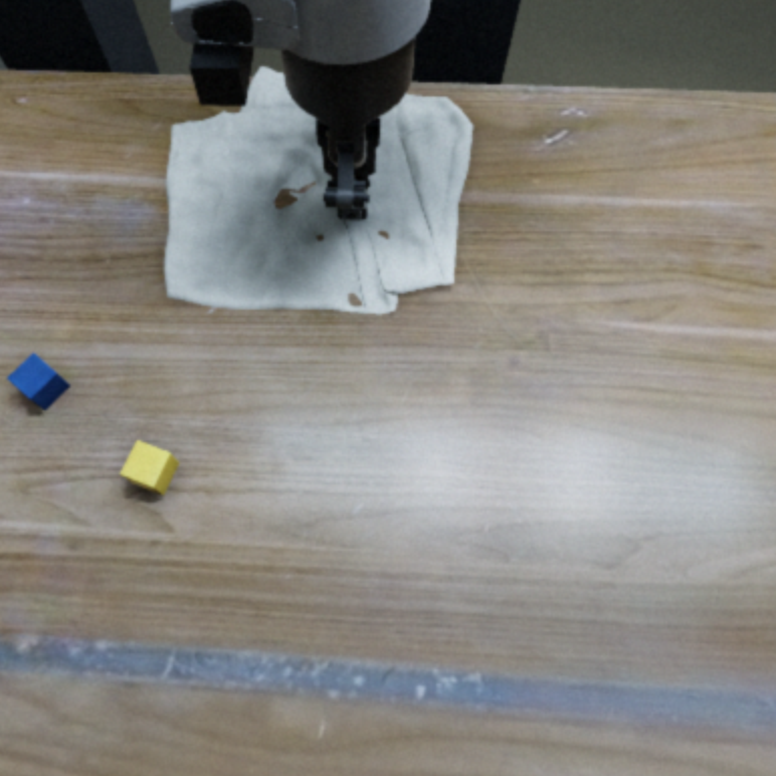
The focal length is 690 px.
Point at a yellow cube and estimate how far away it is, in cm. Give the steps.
Position in the image: (155, 467)
Edge pixels: (129, 457), (172, 478)
Size in pixels = sqrt((172 - 129)^2 + (478 - 457)^2) = 48 px
Actual size: about 3.2 cm
Distance from the camera = focal length * actual size / size in pixels = 690 * 3.2 / 48 = 46.0 cm
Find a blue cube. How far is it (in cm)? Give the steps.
Position in the image: (35, 374)
Edge pixels: (21, 364), (57, 399)
Size in pixels = sqrt((57 - 21)^2 + (399 - 364)^2) = 50 px
Actual size: about 3.4 cm
Distance from the camera = focal length * actual size / size in pixels = 690 * 3.4 / 50 = 46.9 cm
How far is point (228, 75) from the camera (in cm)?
35.4
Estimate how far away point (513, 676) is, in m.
0.41
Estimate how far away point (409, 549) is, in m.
0.44
